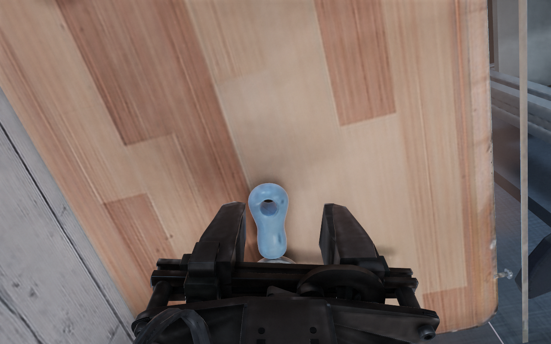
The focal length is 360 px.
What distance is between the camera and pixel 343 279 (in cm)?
12.2

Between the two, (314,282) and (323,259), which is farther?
(323,259)

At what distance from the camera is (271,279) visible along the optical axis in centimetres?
13.2

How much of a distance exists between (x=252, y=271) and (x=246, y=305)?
0.027 m

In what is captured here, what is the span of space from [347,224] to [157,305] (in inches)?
3.14

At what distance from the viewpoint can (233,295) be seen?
13.5 centimetres

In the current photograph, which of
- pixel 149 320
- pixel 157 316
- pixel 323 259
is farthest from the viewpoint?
pixel 323 259

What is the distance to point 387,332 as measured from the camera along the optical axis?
12.0 cm

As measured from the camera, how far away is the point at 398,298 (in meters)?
0.130

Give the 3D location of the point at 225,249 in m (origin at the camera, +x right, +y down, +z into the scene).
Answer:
(-0.019, 0.029, 0.135)

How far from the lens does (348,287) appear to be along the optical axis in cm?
12.9

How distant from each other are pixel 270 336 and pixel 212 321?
2.4cm

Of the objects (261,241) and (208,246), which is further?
(261,241)

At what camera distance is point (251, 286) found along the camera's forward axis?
133mm

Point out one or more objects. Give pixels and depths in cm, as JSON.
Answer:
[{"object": "blue-handled grey spoon", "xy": [273, 240], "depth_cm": 20.6}]

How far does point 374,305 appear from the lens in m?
0.117

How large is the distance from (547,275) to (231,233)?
216 millimetres

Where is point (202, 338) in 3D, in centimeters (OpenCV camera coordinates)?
(-1.8, 4.2, 9.1)
